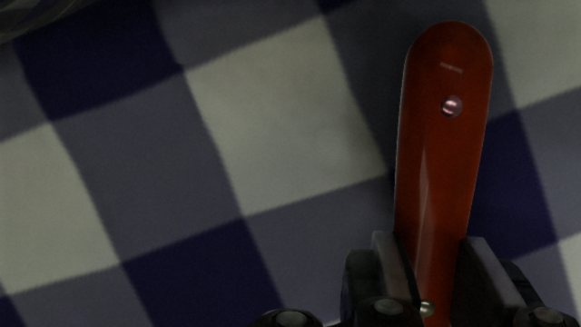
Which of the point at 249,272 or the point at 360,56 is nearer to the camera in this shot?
the point at 360,56

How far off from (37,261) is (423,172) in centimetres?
12.0

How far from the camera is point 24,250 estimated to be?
20.1 cm

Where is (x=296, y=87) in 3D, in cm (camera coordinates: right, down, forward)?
(0.2, -2.1, 18.4)

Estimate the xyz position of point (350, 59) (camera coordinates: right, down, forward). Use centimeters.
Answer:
(1.6, -2.8, 18.1)

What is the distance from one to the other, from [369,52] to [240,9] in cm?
3.6

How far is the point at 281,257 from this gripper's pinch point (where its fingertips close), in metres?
0.047

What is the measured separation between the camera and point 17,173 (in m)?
0.193

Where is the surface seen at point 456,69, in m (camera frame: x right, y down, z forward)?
(0.036, -0.020, 0.145)

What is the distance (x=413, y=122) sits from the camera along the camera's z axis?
0.493ft

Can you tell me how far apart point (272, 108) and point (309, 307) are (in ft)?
0.206

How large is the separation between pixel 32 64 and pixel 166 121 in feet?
0.130

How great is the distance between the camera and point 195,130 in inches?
7.41

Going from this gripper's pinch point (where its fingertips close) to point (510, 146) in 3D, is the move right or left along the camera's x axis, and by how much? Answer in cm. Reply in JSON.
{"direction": "right", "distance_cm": 2.8}

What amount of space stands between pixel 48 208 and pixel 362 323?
0.114 m

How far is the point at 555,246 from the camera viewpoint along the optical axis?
197 mm

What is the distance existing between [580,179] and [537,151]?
1.5 centimetres

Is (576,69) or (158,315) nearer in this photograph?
(576,69)

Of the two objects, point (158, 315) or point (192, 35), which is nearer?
point (192, 35)

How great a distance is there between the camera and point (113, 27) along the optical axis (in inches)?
7.14

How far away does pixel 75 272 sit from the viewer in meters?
0.203

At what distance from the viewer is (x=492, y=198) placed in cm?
19.3

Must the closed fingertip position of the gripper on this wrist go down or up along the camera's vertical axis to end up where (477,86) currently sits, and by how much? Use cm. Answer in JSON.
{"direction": "up", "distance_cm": 4.4}

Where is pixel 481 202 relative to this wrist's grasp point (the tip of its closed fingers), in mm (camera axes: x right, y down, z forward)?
(22, -16, 24)

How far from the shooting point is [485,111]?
15.0 centimetres
